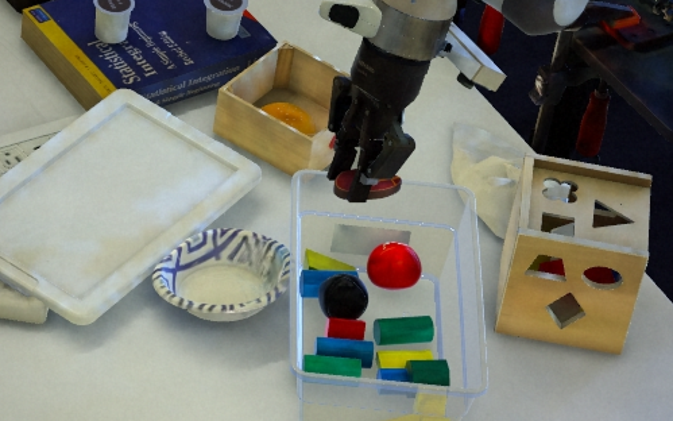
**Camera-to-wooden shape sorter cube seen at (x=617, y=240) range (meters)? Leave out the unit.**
3.08

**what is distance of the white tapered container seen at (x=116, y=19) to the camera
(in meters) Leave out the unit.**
3.34

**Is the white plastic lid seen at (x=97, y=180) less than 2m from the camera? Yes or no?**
no

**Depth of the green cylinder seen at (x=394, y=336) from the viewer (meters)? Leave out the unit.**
3.08

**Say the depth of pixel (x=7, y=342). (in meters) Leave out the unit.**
3.02

